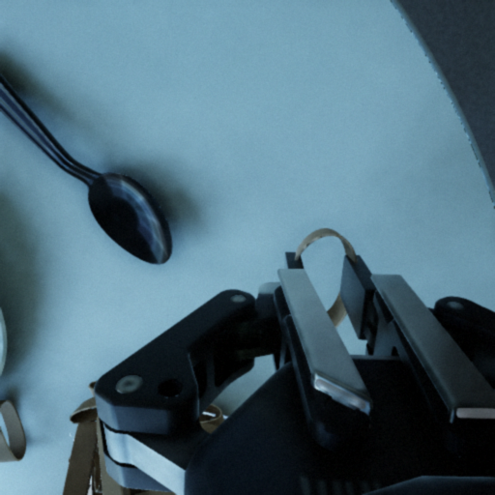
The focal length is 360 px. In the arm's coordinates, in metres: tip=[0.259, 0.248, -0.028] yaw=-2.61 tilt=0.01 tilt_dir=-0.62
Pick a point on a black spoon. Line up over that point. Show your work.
Black spoon: at (149, 241)
Spot straight below the gripper: (309, 244)
Error right in the picture ~ -0.093 m
Error up in the picture ~ 0.002 m
Picture right, in the arm's axes = (cos(yaw), sin(yaw)) = (cos(-2.61), sin(-2.61)) = (-0.862, -0.507)
Picture up, in the arm's axes = (-sin(yaw), cos(yaw)) = (0.507, -0.862)
Move = error right * picture right + error up * picture up = -0.093 * (-0.862, -0.507) + 0.002 * (0.507, -0.862) = (0.081, 0.045) m
Goal = tip + move = (0.259, 0.248) + (0.081, 0.045) = (0.340, 0.293) m
Length of the move = sqrt(0.081**2 + 0.045**2) = 0.093 m
Lined up before the move (within 0.02 m)? 0.093 >= 0.02, so no
